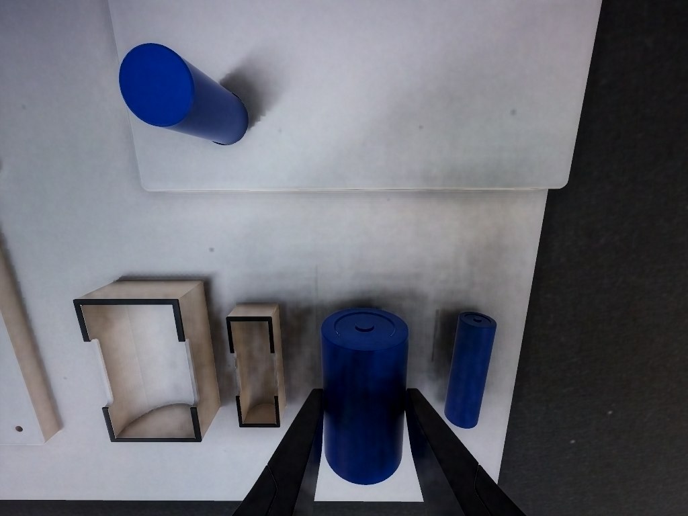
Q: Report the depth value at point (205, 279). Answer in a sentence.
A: That's 5.0 inches.
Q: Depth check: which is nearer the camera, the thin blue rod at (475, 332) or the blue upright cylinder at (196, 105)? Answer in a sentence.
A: I'd say the blue upright cylinder.
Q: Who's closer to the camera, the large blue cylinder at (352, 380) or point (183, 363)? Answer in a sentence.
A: The large blue cylinder at (352, 380) is in front.
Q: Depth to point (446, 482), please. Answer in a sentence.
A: It's roughly 3.0 inches from the lens.
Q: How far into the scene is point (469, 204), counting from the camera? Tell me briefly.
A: Maybe 4.7 inches.
